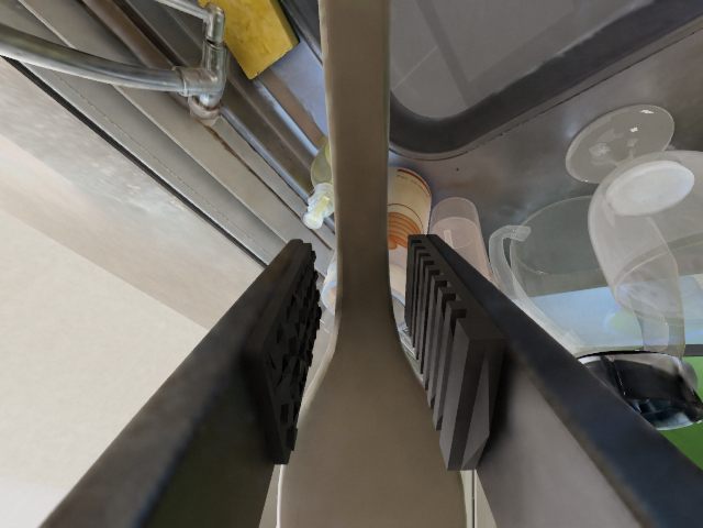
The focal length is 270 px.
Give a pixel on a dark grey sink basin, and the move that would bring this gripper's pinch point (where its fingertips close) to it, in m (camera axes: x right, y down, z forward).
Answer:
(566, 79), offset (0.206, -0.184, 0.190)

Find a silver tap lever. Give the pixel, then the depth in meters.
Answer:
(213, 29), 0.231 meters

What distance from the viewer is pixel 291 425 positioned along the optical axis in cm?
4.2

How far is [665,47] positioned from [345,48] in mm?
326

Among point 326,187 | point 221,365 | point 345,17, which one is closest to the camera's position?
point 221,365

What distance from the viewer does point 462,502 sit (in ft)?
0.238

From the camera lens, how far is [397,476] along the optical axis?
0.236 ft

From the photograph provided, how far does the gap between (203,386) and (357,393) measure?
0.053 m

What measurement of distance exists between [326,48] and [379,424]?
9.5 cm

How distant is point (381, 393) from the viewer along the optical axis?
0.229ft

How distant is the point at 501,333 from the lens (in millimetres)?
30

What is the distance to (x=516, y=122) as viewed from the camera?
284 mm

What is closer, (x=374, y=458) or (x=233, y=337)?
(x=233, y=337)

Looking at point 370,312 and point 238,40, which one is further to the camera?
point 238,40

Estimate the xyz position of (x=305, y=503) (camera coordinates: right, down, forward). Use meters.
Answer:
(-0.013, 0.067, 0.074)

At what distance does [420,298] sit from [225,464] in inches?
1.56

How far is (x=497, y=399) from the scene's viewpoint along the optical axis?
31mm

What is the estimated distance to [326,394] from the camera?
70mm

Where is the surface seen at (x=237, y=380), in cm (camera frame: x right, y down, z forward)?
(-1.2, 1.3, 2.9)
